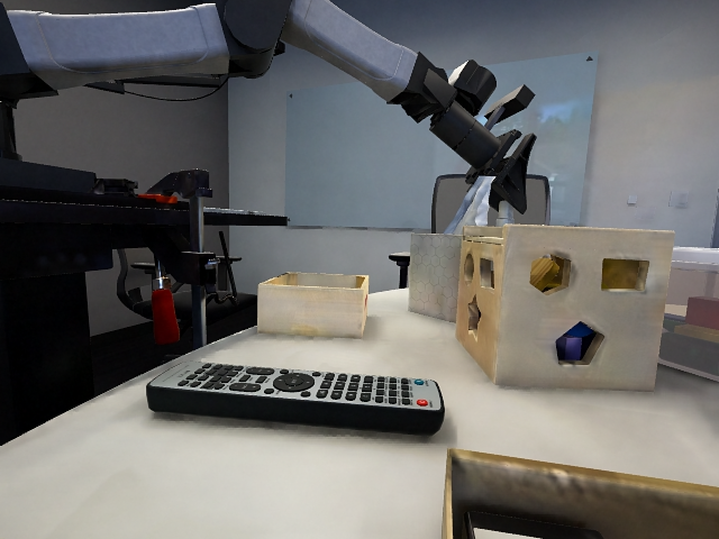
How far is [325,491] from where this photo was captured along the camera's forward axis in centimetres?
17.6

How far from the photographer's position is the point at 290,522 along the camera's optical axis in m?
0.156

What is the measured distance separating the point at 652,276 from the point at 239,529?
1.137 feet

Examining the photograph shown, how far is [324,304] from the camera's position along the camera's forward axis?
422 millimetres

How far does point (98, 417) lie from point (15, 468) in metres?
0.052

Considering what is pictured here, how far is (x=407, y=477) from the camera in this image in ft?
0.615

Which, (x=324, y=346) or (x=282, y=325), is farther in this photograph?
(x=282, y=325)

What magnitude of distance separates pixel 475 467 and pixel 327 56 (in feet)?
1.692

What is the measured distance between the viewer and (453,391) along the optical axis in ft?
0.959

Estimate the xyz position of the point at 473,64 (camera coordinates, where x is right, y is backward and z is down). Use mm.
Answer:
(180, -544, -323)

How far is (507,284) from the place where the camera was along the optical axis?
0.294m

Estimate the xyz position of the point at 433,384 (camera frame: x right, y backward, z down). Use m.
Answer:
(0.054, -0.254, 0.085)

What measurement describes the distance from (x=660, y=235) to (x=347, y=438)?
298 millimetres

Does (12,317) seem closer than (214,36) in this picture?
Yes

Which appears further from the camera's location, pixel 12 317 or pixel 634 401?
pixel 12 317

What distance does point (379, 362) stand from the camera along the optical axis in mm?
352

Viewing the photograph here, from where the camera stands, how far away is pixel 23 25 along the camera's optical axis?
13.23 inches
